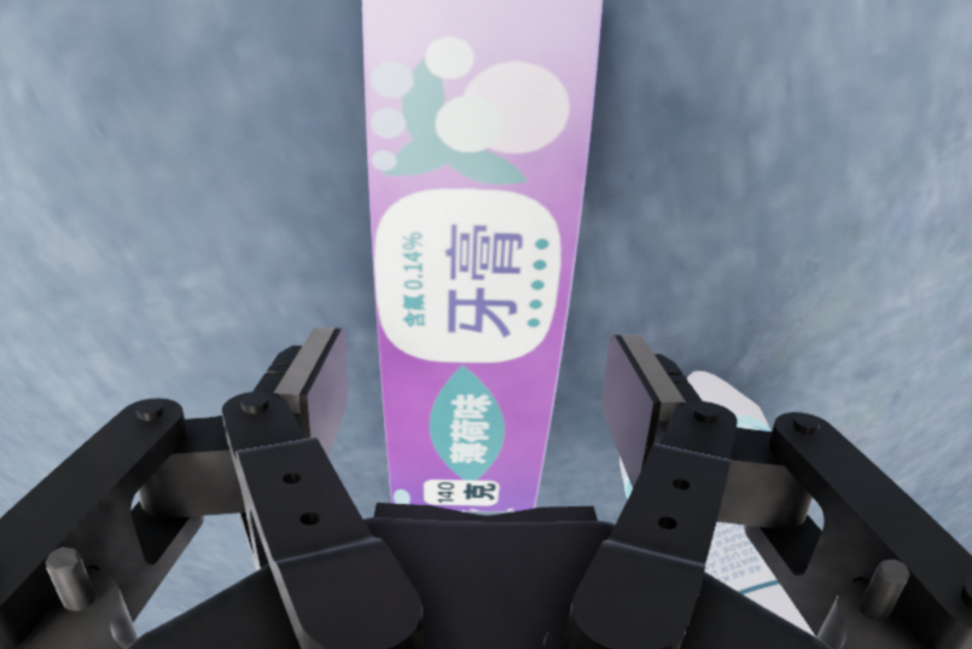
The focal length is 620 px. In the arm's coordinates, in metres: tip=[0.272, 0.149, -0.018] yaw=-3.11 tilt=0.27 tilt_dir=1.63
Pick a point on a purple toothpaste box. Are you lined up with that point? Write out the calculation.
Purple toothpaste box: pixel (466, 309)
Where the gripper would land: (476, 310)
Error right in the picture ≈ -0.002 m
Error up in the picture ≈ 0.000 m
Picture right, in the arm's axes = (cos(yaw), sin(yaw)) = (cos(-3.11), sin(-3.11)) = (-1.000, -0.032)
Picture up, in the arm's axes = (-sin(yaw), cos(yaw)) = (0.032, -1.000)
Move = error right × picture right + error up × picture up = -0.002 × (-1.000, -0.032) + 0.000 × (0.032, -1.000) = (0.002, 0.000) m
New position = tip + move = (0.272, 0.149) + (0.002, 0.000) = (0.274, 0.149) m
Distance to move = √(0.002² + 0.000²) = 0.002 m
Lined up (within 0.02 m)? 0.002 < 0.02, so yes
